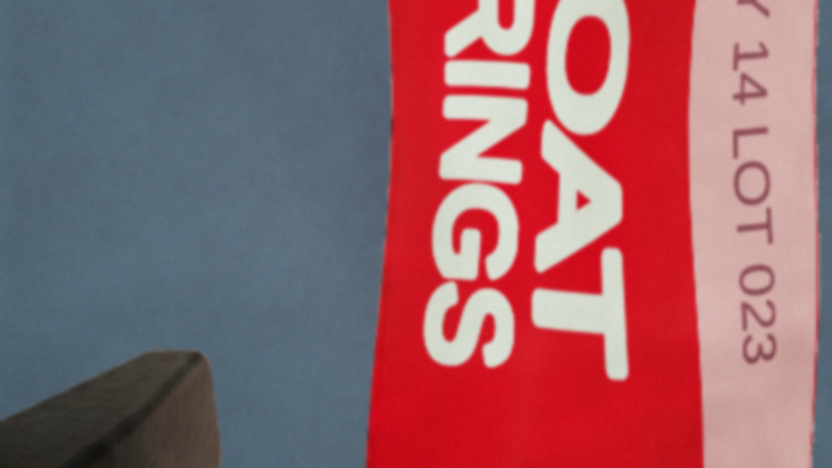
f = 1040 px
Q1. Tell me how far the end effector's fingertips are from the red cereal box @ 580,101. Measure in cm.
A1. About 2.8 centimetres

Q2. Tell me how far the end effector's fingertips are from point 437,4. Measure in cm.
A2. About 3.9 centimetres

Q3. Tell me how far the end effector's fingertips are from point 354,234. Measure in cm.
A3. About 13.9 centimetres

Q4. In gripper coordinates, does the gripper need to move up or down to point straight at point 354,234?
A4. Down

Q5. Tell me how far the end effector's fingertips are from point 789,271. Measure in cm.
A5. About 1.8 centimetres

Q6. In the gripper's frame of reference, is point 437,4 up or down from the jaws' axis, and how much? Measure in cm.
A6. Up 2.9 centimetres

